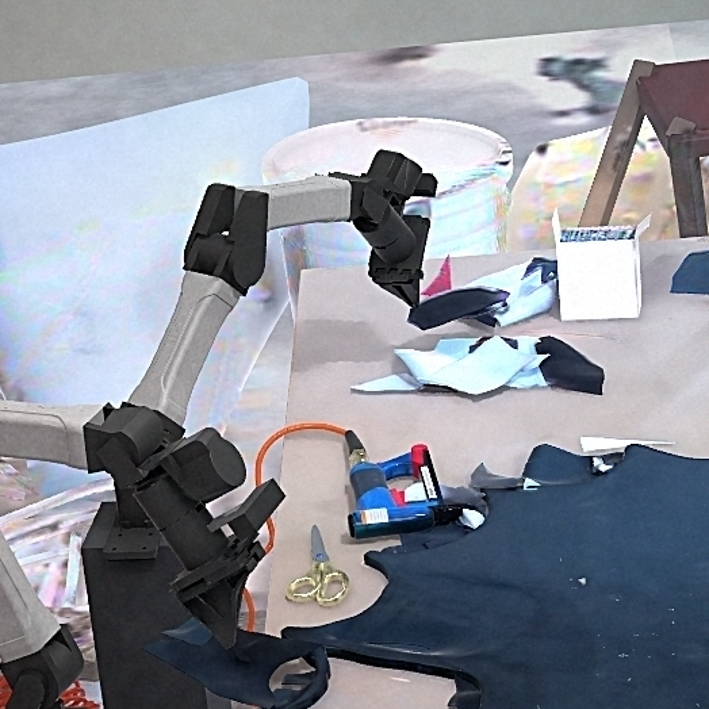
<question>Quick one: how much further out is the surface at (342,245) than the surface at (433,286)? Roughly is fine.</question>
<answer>0.9 m</answer>
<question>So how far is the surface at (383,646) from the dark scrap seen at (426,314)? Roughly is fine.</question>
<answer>0.9 m</answer>
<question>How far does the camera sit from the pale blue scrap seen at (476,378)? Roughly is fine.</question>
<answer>4.8 m</answer>
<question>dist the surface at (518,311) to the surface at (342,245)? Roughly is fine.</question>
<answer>1.1 m</answer>
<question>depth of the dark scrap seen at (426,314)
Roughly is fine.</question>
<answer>4.9 m</answer>
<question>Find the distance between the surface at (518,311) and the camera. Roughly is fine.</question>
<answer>5.0 m</answer>
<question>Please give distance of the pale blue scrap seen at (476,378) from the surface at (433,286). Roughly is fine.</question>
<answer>0.4 m</answer>
